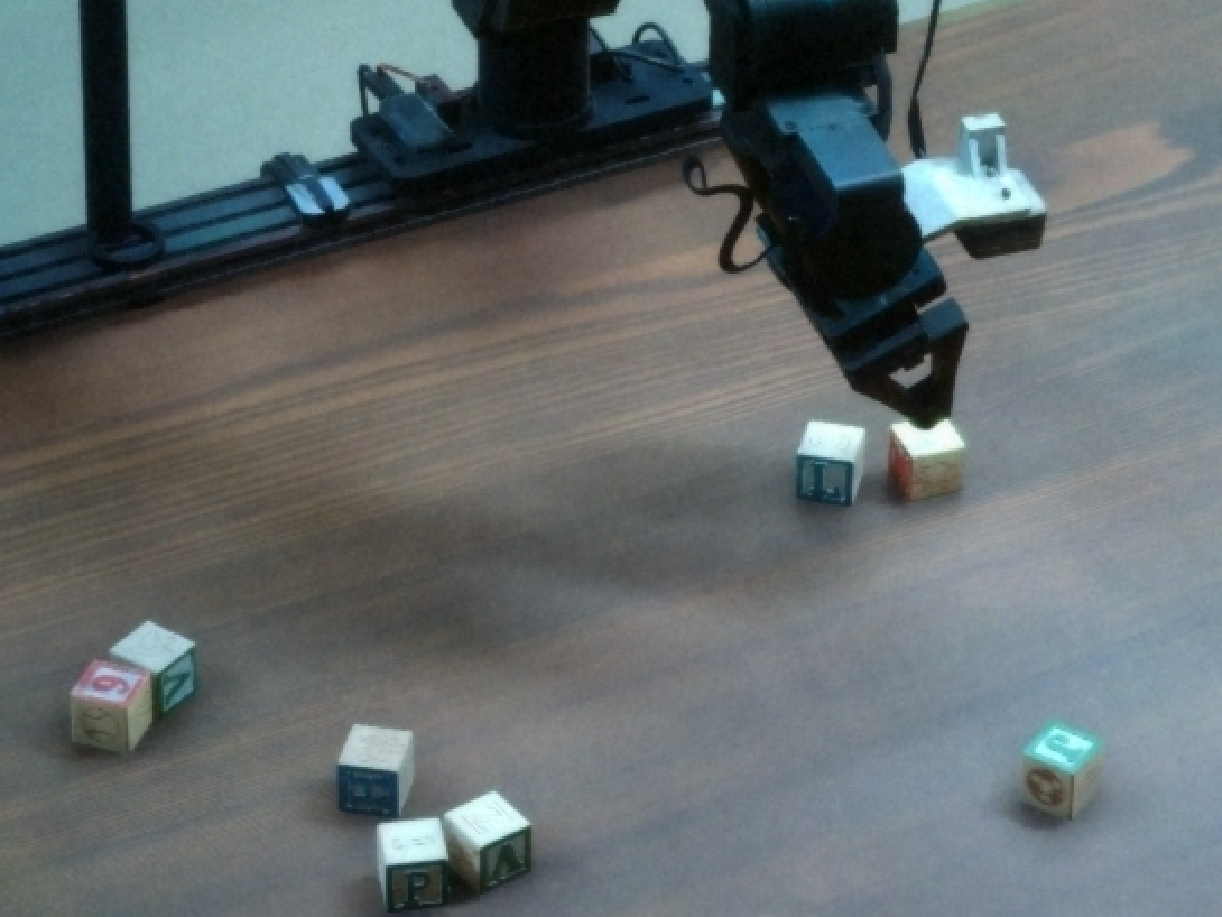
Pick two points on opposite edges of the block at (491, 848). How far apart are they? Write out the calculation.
True span ~ 4.1 cm
Opposite edges: (470, 803), (507, 882)
Span in pixels = sqrt((507 - 470)**2 + (882 - 803)**2) = 87 px
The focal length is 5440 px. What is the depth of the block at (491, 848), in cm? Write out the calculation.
Depth = focal length * true span / span in pixels = 5440 * 4.1 / 87 = 256.4 cm
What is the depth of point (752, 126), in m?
2.648
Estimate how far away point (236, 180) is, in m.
4.373
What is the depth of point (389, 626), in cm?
271.6
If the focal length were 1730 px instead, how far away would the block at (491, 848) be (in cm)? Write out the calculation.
Depth = focal length * true span / span in pixels = 1730 * 4.1 / 87 = 81.5 cm
